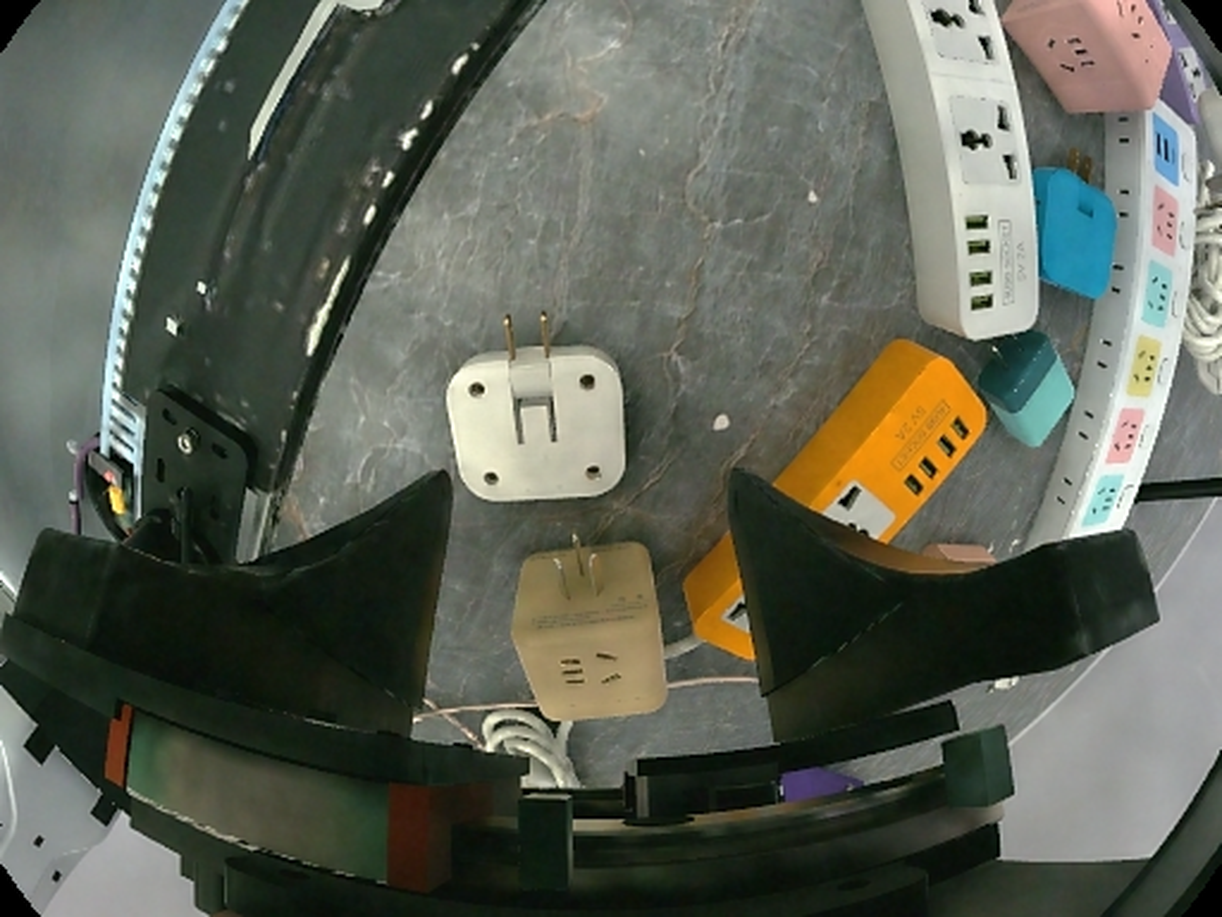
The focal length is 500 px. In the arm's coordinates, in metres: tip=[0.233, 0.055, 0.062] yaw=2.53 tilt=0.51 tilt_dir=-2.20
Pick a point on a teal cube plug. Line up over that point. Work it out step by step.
Teal cube plug: at (1010, 378)
Spot straight below the gripper: (586, 408)
Offset right in the picture ≈ 0.189 m
Offset up in the picture ≈ 0.019 m
Picture right, in the arm's axes = (cos(yaw), sin(yaw)) = (cos(2.53), sin(2.53)) = (-0.819, 0.574)
Picture up, in the arm's axes = (-sin(yaw), cos(yaw)) = (-0.574, -0.819)
Move = offset right × picture right + offset up × picture up = 0.189 × (-0.819, 0.574) + 0.019 × (-0.574, -0.819) = (-0.166, 0.093) m
Target = tip + move = (0.233, 0.055) + (-0.166, 0.093) = (0.067, 0.148) m
Distance to move = √((-0.166)² + 0.093²) = 0.190 m
Lined up before the move (within 0.02 m)? 0.190 ≥ 0.02, so no
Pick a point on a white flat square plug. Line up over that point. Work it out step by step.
White flat square plug: at (559, 447)
Spot straight below the gripper: (586, 408)
Offset right in the picture ≈ -0.010 m
Offset up in the picture ≈ -0.015 m
Picture right, in the arm's axes = (cos(yaw), sin(yaw)) = (cos(2.53), sin(2.53)) = (-0.819, 0.574)
Picture up, in the arm's axes = (-sin(yaw), cos(yaw)) = (-0.574, -0.819)
Move = offset right × picture right + offset up × picture up = -0.010 × (-0.819, 0.574) + (-0.015) × (-0.574, -0.819) = (0.017, 0.007) m
Target = tip + move = (0.233, 0.055) + (0.017, 0.007) = (0.250, 0.062) m
Distance to move = √(0.017² + 0.007²) = 0.018 m
Lined up before the move (within 0.02 m)? 0.018 < 0.02, so yes
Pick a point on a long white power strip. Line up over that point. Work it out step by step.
Long white power strip: at (1139, 314)
Spot straight below the gripper: (586, 408)
Offset right in the picture ≈ 0.284 m
Offset up in the picture ≈ 0.066 m
Picture right, in the arm's axes = (cos(yaw), sin(yaw)) = (cos(2.53), sin(2.53)) = (-0.819, 0.574)
Picture up, in the arm's axes = (-sin(yaw), cos(yaw)) = (-0.574, -0.819)
Move = offset right × picture right + offset up × picture up = 0.284 × (-0.819, 0.574) + 0.066 × (-0.574, -0.819) = (-0.270, 0.109) m
Target = tip + move = (0.233, 0.055) + (-0.270, 0.109) = (-0.037, 0.164) m
Distance to move = √((-0.270)² + 0.109²) = 0.291 m
Lined up before the move (within 0.02 m)? 0.291 ≥ 0.02, so no
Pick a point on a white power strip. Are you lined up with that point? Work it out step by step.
White power strip: at (963, 115)
Spot straight below the gripper: (586, 408)
Offset right in the picture ≈ 0.135 m
Offset up in the picture ≈ 0.121 m
Picture right, in the arm's axes = (cos(yaw), sin(yaw)) = (cos(2.53), sin(2.53)) = (-0.819, 0.574)
Picture up, in the arm's axes = (-sin(yaw), cos(yaw)) = (-0.574, -0.819)
Move = offset right × picture right + offset up × picture up = 0.135 × (-0.819, 0.574) + 0.121 × (-0.574, -0.819) = (-0.180, -0.022) m
Target = tip + move = (0.233, 0.055) + (-0.180, -0.022) = (0.053, 0.033) m
Distance to move = √((-0.180)² + (-0.022)²) = 0.181 m
Lined up (within 0.02 m)? 0.181 ≥ 0.02, so no
